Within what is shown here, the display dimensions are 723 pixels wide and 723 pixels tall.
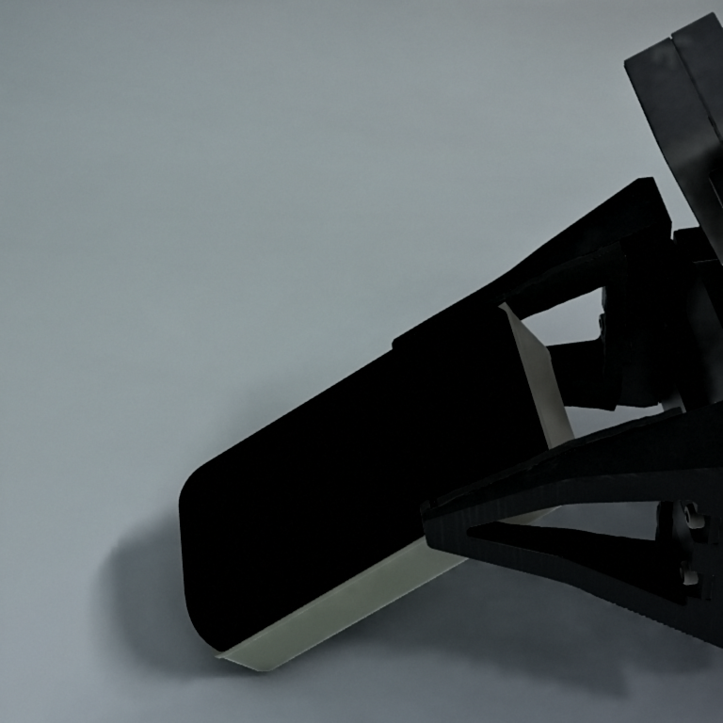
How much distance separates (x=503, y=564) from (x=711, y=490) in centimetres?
5.9

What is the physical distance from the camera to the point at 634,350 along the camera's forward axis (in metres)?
0.397

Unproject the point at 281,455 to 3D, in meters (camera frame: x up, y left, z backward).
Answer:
(-0.024, 0.021, -0.371)

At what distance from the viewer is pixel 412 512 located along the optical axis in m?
0.345

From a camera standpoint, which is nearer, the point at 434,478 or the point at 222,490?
the point at 434,478

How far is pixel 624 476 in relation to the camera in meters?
0.319

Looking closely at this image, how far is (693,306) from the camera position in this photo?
36.2cm

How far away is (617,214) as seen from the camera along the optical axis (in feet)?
1.233

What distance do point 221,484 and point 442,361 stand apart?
0.070m

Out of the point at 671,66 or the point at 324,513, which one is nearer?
the point at 671,66

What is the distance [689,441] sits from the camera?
31.6 centimetres

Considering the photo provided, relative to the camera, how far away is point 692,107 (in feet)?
0.992

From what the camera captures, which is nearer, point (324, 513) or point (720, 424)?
point (720, 424)

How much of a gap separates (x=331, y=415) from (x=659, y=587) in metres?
0.093

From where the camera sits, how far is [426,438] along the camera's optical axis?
1.130 feet

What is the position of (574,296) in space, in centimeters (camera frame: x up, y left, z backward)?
(1.7, -5.6, -37.6)

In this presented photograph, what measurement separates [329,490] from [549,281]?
8.0cm
